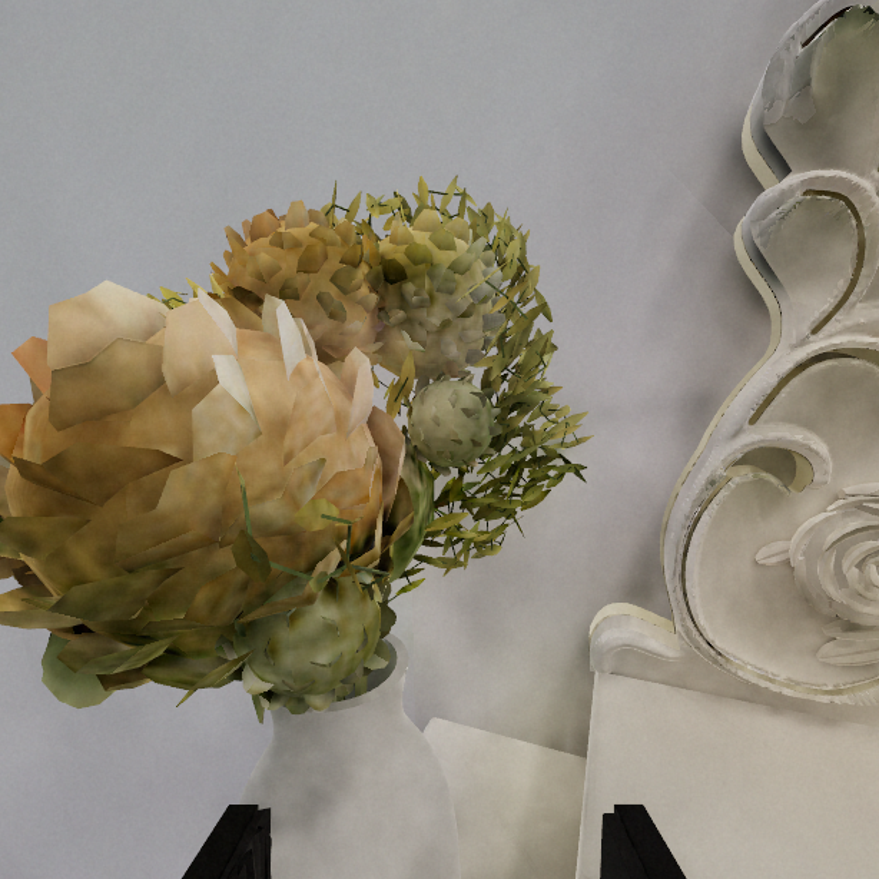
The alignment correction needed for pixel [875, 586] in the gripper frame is 7.7 inches right and 1.2 inches up.
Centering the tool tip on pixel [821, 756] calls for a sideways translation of 7.2 inches right.
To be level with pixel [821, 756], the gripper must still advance 4.4 inches.
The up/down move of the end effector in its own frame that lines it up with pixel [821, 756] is 2.2 inches down.
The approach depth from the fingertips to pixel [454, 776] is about 8.1 inches.
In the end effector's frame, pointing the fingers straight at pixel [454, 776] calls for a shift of 0.3 inches right and 5.5 inches down.
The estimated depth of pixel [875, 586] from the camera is 8.0 inches.
